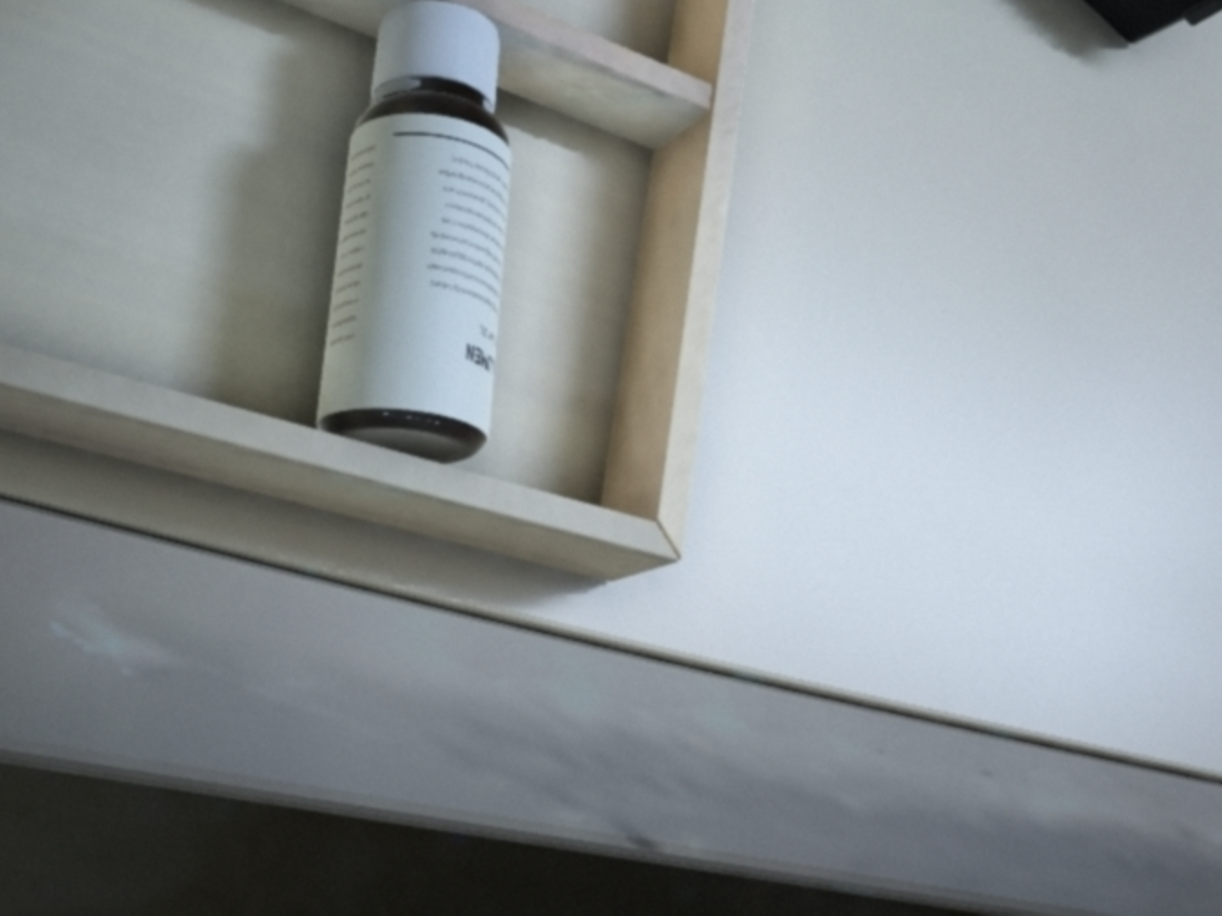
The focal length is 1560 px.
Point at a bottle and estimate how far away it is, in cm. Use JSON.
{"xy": [408, 290], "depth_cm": 24.4}
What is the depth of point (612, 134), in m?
0.31
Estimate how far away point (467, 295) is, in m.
0.25
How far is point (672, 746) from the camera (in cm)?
28.0
